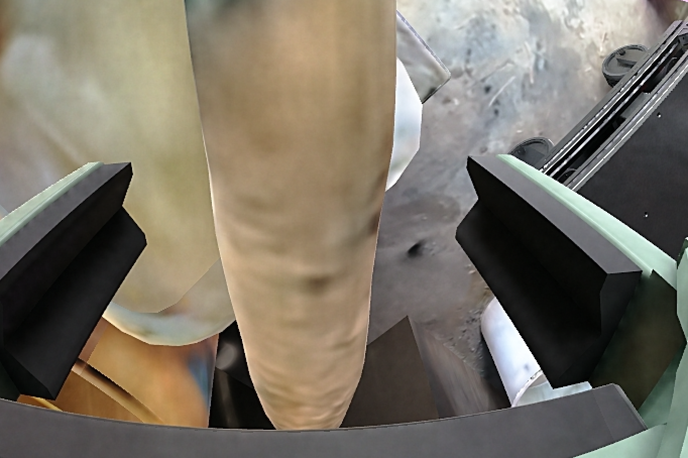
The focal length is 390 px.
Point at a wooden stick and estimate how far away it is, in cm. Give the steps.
Position in the image: (297, 203)
Opposite edges: (204, 147), (393, 138)
Size in pixels = √((393 - 204)² + (147 - 138)²) = 189 px
Actual size ≈ 4.7 cm
Distance from the camera = focal length × actual size / size in pixels = 390 × 4.7 / 189 = 9.7 cm
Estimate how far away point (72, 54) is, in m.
0.101
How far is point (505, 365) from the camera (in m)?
0.930
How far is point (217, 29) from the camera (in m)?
0.070
